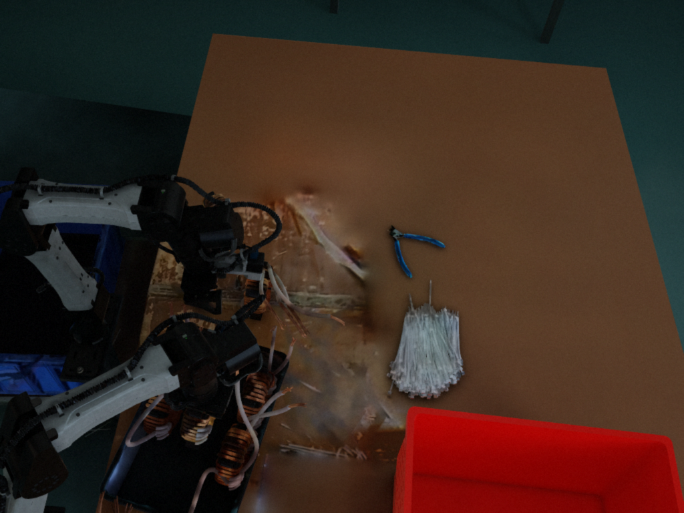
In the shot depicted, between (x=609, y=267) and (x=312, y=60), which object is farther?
(x=312, y=60)

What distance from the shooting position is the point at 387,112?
1948 millimetres

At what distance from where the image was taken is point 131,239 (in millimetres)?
2366

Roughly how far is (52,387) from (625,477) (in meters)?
1.530

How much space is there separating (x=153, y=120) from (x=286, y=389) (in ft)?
6.681

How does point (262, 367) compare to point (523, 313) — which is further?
point (523, 313)

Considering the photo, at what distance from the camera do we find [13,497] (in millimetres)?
974

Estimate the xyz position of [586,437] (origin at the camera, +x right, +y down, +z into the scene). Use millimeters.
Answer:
(406, 301, 1151)

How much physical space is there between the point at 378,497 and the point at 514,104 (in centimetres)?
120.7

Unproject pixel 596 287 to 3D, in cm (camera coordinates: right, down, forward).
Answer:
(60.2, 7.4, 164.4)

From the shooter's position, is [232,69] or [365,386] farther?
[232,69]

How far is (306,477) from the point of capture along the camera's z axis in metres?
1.333

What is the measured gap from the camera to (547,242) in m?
1.714

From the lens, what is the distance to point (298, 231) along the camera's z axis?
66.14 inches

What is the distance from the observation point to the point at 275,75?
2008 millimetres

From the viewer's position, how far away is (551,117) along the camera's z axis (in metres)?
1.983

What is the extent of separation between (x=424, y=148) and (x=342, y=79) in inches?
13.54
